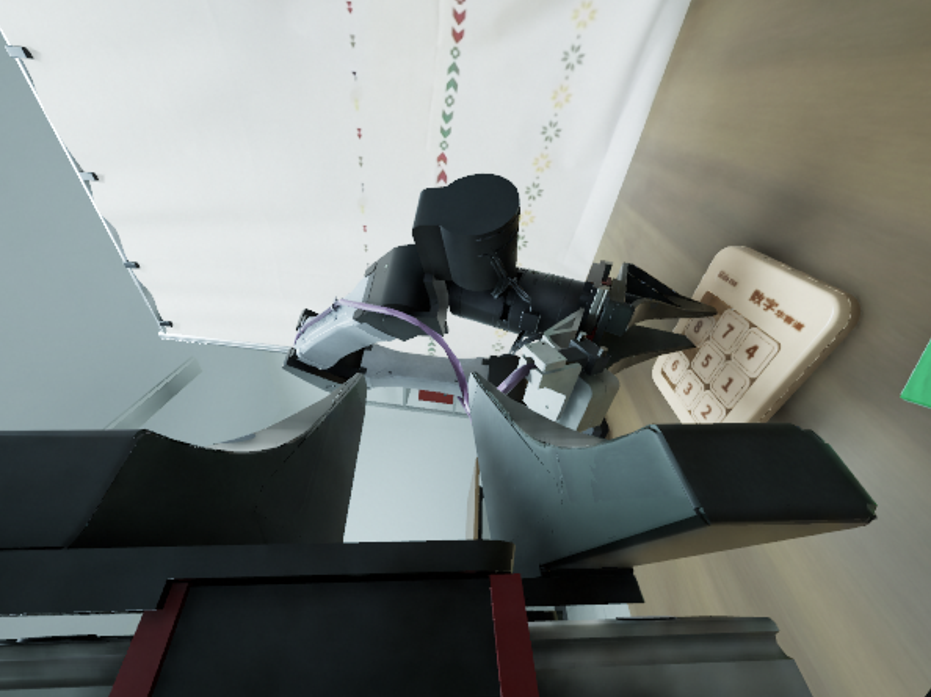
- In this image, is the beige puzzle tray located at (759,288) less than 13cm from the tips of the fingers?
= no
- Does the beige block located at (729,376) lie left or right of the jaws?
= right
- Current distance from fingertips to the point at (698,231) in cm?
= 33
- gripper to the point at (873,285): go left or go right?
= right
- How far in front of the end effector tip, along its axis, is the beige block located at (729,376) in cm?
= 4
- If I wanted my jaws lined up with the point at (779,198), how far would I slide sideways in cm? Count left as positive.
= -25
- In the direction the gripper is pointing, how far off is the point at (779,198) in cm?
= 14
- Along the approach direction, how far is the point at (873,285) past the fingertips in cm?
= 4
